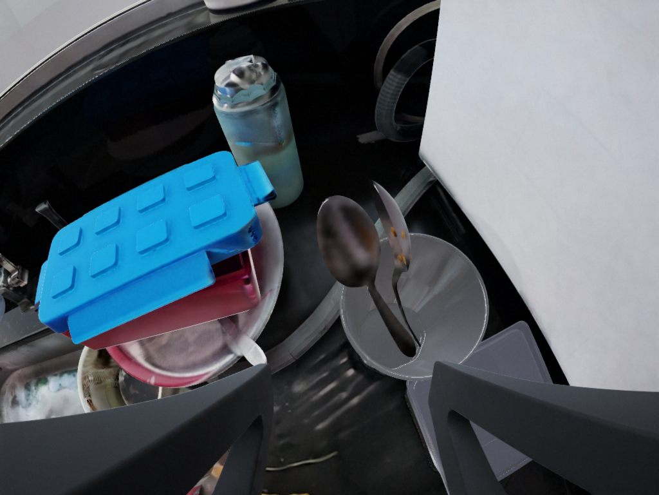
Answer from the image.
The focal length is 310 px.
**Question:** Aligning with pixel [419, 69]. Lateral correction? Vertical correction? Use centimetres. A rough figure will do. Say it as you would aloud.
**Answer:** ten centimetres right and twenty-one centimetres up

**Question:** Say whether the steel spoon at [398, 227] is left of the gripper.
**Answer:** no

**Question:** How should the jaws travel relative to themselves to get to the dark grey ribbed hose at [398, 77]? Use centimetres. A rough figure will do. Say it as you would aloud.
**Answer:** six centimetres right, seventeen centimetres up and twenty-three centimetres forward

**Question:** Quick check: fingertips to the steel spoon at [398, 227], along the approach axis, how far? Use centimetres. A rough figure will do. Say it as you would aloud.
**Answer:** seven centimetres

**Question:** how should the end effector move to reach pixel [272, 205], relative to itself
Use centimetres. A rough figure will do. Say it as you would aloud.
**Answer:** seven centimetres left, four centimetres up and twenty-eight centimetres forward

**Question:** up or down in the picture so the gripper points at the steel spoon at [398, 227]
**Answer:** up

**Question:** What three-part shift, in the hand's frame, reaches pixel [152, 91]? Use centimetres. A rough figure will do. Say it as you would aloud.
**Answer:** eighteen centimetres left, sixteen centimetres up and nineteen centimetres forward

**Question:** I need to line up with the grey curved band at [325, 310]. How far sideways? Use centimetres. A rough figure will do. Say it as you would aloud.
**Answer:** one centimetre left

